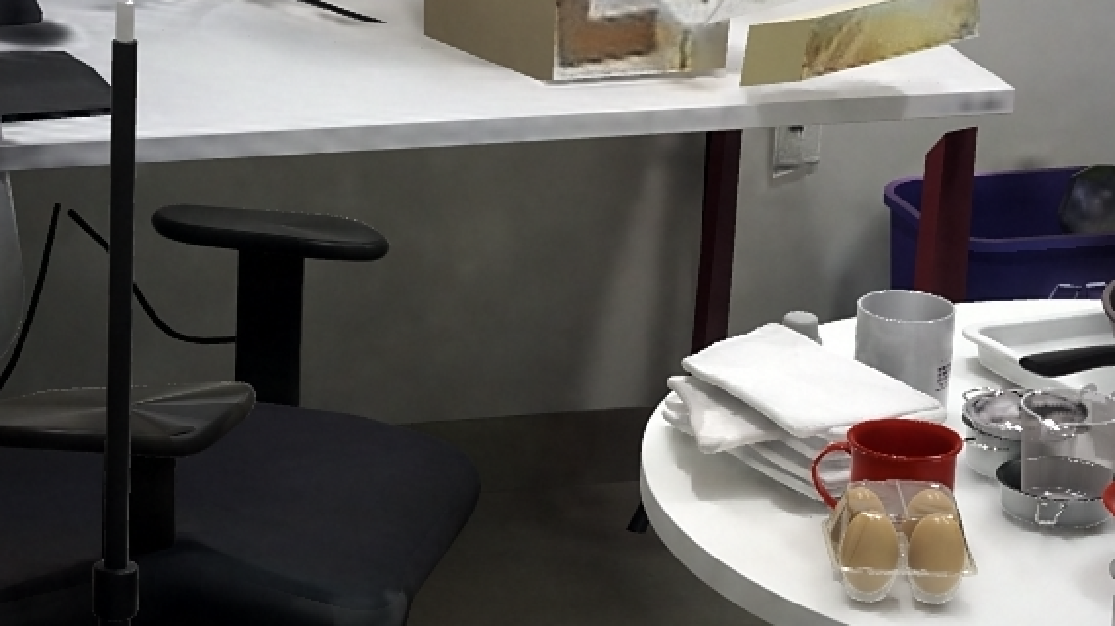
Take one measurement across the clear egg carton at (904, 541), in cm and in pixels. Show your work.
Physical size ≈ 11.3 cm
Opposite edges: (825, 539), (968, 543)
Size in the image = √((968 - 825)² + (543 - 539)²) = 143 px
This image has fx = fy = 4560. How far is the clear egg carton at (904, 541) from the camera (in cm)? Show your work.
Depth = focal length × physical size / size in the image = 4560 × 11.3 / 143 = 360.3 cm
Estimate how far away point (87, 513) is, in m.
4.133
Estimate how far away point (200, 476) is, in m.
4.213
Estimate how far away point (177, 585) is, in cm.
393.9
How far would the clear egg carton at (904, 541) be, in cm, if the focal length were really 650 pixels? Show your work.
Depth = focal length × physical size / size in the image = 650 × 11.3 / 143 = 51.4 cm
